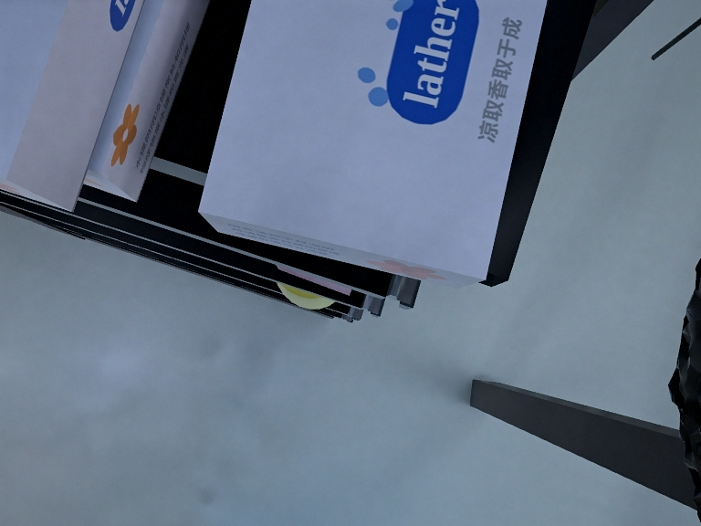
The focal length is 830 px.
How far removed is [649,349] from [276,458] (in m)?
0.62

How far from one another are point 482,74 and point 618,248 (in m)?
1.24

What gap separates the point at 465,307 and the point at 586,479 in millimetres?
332

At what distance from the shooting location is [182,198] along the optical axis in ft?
1.38

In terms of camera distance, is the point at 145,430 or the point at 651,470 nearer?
the point at 651,470

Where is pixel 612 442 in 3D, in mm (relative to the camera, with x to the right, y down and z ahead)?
(219, 150, 692)

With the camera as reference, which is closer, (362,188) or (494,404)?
(362,188)

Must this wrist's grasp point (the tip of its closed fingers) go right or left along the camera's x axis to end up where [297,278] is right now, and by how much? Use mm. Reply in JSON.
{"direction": "left", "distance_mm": 34}

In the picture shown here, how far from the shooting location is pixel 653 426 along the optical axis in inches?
26.10

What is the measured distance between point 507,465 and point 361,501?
237 millimetres

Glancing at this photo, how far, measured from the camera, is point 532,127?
20.8cm

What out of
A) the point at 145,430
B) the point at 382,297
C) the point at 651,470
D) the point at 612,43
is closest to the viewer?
the point at 382,297

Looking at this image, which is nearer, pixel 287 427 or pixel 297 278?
pixel 297 278

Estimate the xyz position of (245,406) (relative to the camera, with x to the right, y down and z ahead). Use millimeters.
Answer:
(-165, 225, 1299)

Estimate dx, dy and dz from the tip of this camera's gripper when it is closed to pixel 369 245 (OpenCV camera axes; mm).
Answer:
(10, -8, 69)

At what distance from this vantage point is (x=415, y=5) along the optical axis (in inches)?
6.82

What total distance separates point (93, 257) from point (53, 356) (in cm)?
16.6

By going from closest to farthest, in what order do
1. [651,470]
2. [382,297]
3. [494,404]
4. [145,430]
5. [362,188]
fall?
[362,188], [382,297], [651,470], [494,404], [145,430]

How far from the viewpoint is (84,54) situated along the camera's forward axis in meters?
0.14

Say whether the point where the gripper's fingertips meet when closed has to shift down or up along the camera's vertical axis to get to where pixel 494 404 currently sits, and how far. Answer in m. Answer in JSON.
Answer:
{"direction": "down", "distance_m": 0.190}

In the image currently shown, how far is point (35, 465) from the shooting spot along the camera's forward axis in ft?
4.19

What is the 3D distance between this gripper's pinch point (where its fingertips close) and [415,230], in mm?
73

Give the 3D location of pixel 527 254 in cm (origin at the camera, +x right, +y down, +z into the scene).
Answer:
(28.5, -1.4, 134.0)

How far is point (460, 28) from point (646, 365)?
1.26 meters

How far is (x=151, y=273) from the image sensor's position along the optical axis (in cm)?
131.0

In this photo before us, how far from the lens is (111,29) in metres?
0.15

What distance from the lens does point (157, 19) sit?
0.550ft
